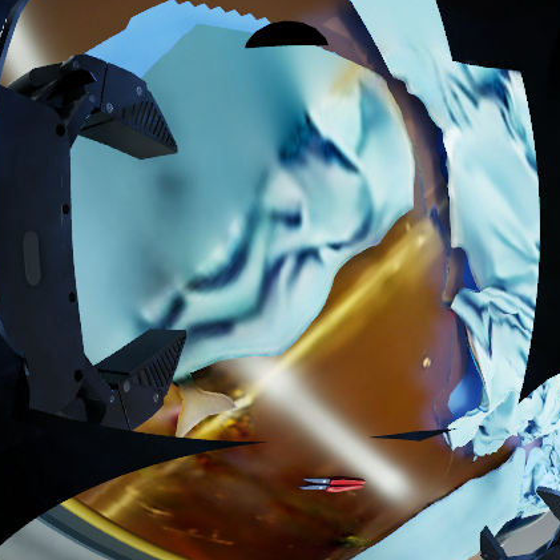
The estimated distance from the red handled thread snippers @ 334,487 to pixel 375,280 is 27.9 cm.
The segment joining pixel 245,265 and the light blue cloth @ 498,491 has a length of 94.2 cm.
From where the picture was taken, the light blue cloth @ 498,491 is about 55.9 cm away.
